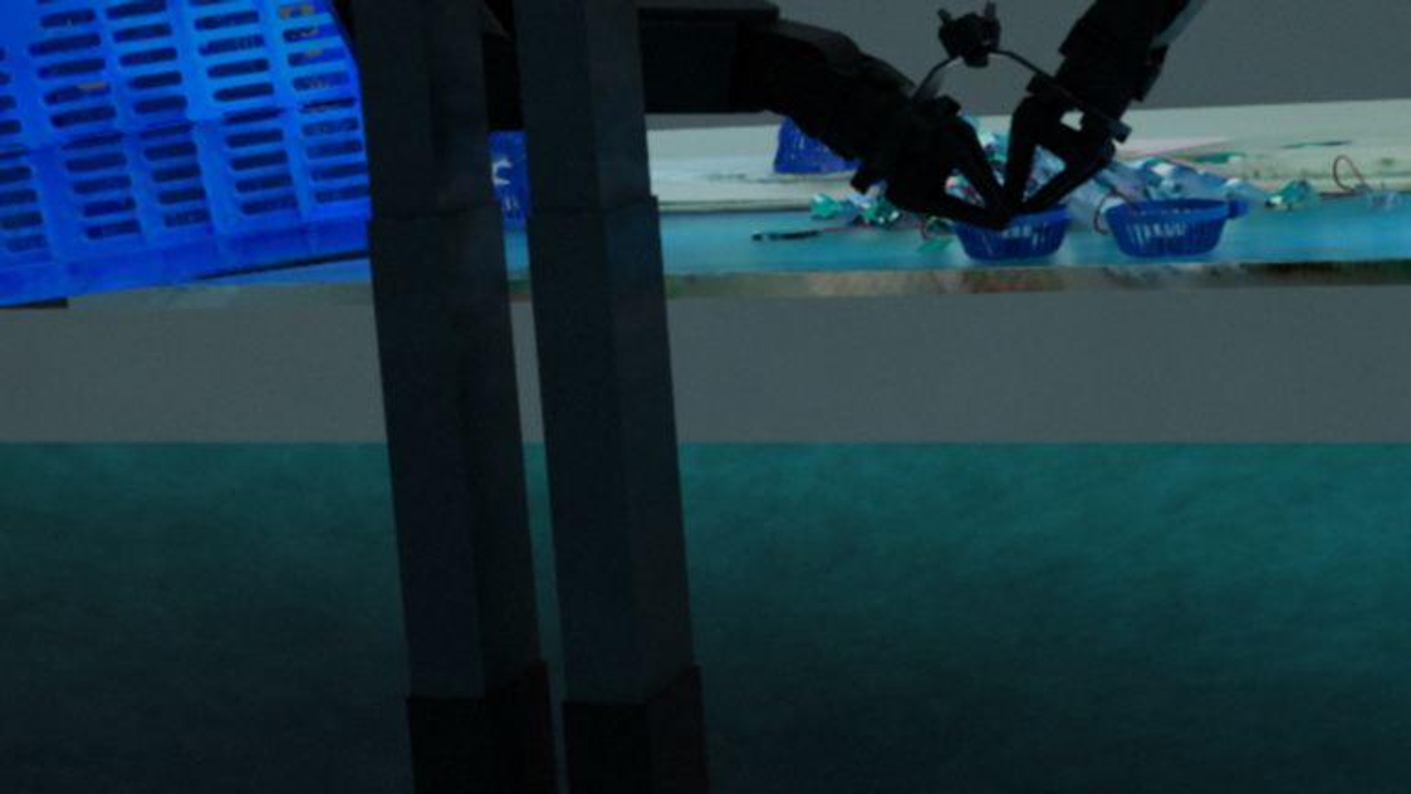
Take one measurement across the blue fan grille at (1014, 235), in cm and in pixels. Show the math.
Physical size ≈ 7.5 cm
Edges: (963, 244), (1067, 226)
Size in the image = √((1067 - 963)² + (244 - 226)²) = 106 px
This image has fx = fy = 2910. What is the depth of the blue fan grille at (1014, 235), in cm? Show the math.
Distance = focal length × physical size / size in the image = 2910 × 7.5 / 106 = 205.9 cm
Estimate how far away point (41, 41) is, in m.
2.244
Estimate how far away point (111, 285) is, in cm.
229.4
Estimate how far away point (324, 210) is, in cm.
231.3
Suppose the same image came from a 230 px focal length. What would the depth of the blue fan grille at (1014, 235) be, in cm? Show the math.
Distance = focal length × physical size / size in the image = 230 × 7.5 / 106 = 16.3 cm
